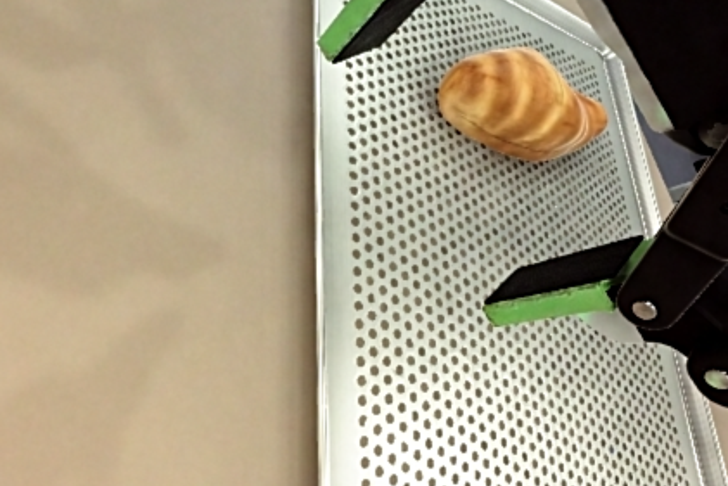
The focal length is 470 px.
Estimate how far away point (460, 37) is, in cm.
31.3
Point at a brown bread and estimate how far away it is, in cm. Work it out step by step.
Pixel: (478, 89)
Edges: (487, 145), (553, 67)
Span in pixels = sqrt((553 - 487)**2 + (145 - 67)**2) = 102 px
Actual span ~ 6.0 cm
Distance from the camera = focal length * actual span / span in pixels = 470 * 6.0 / 102 = 27.6 cm
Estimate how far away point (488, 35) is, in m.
0.335
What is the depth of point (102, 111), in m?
0.178
